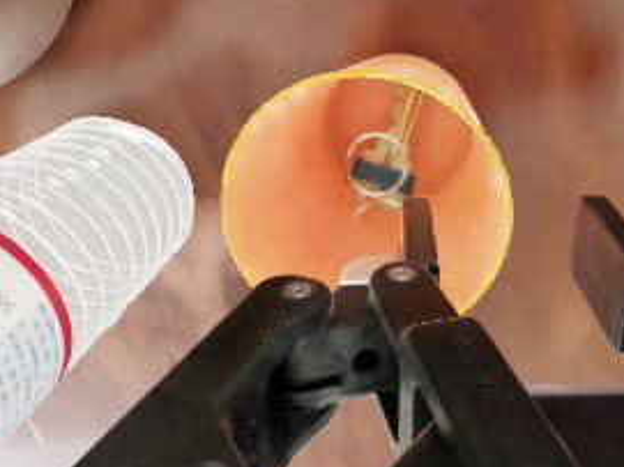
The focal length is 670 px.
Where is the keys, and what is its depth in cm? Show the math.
Position in the image: (390, 157)
Edges: (347, 148), (407, 152)
Apparent size = sqrt((407 - 347)^2 + (152 - 148)^2) = 60 px
True size ≈ 2.1 cm
Distance = focal length * true size / apparent size = 670 * 2.1 / 60 = 23.4 cm
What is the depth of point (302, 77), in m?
0.249
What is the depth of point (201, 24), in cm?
24.5
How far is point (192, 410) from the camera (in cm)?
8.8
